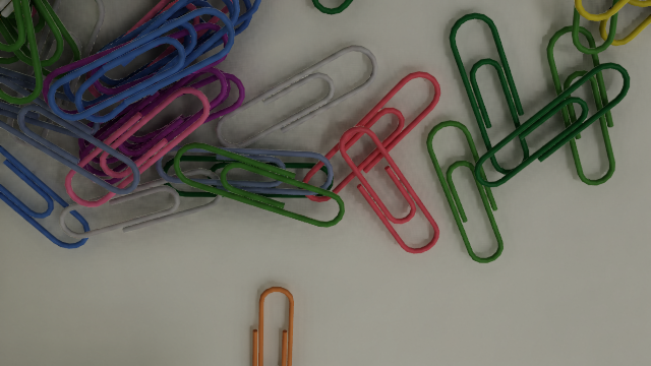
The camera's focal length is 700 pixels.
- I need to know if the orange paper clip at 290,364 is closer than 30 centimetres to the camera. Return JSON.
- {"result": true}
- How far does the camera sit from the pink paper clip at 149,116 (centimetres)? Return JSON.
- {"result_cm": 11.5}
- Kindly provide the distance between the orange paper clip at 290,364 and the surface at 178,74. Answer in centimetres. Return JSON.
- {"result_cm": 6.8}
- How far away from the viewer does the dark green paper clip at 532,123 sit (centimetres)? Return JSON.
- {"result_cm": 12.2}
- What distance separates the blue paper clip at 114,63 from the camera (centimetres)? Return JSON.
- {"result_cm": 10.6}
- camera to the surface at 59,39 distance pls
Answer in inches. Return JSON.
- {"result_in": 4.2}
